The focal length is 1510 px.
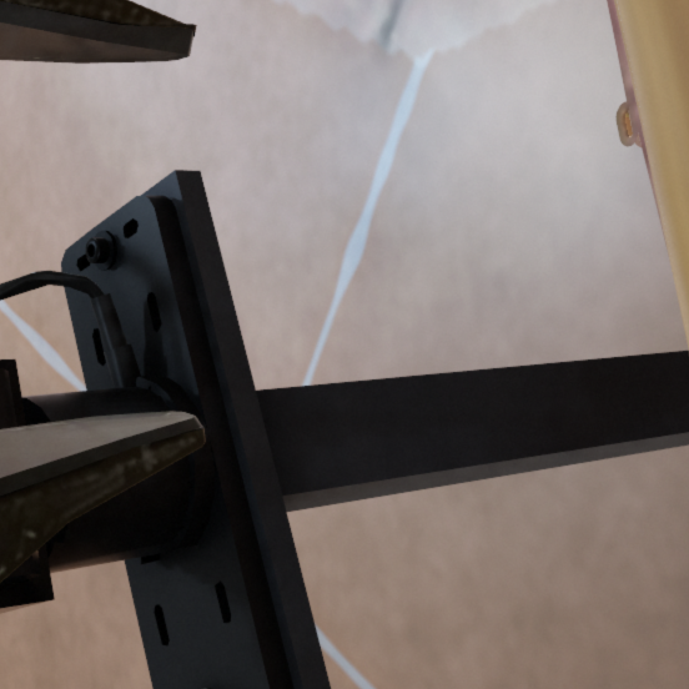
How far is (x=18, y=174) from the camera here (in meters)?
1.548

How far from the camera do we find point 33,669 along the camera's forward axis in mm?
1573

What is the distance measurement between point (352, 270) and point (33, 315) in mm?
473

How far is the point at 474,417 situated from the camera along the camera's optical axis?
0.661 meters

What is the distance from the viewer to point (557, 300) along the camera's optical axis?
3.440 feet

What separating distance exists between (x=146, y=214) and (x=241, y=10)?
74.7 centimetres

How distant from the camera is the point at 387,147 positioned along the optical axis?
3.807ft

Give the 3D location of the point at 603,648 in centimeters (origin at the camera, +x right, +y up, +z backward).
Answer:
(17.6, -20.5, -103.9)

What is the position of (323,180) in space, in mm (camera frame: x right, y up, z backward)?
(-17, 133, -1215)

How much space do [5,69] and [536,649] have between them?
2.767 feet

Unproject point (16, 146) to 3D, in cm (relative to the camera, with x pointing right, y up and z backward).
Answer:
(-33.8, 20.4, -154.7)

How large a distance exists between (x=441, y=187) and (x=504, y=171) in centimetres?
6.3

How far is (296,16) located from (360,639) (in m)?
0.506

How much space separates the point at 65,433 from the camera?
23.1 centimetres

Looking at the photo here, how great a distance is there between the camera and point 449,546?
44.80 inches

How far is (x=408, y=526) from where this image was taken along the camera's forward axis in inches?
46.00

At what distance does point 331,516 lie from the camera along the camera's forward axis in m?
1.232

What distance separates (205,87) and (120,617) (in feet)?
1.675
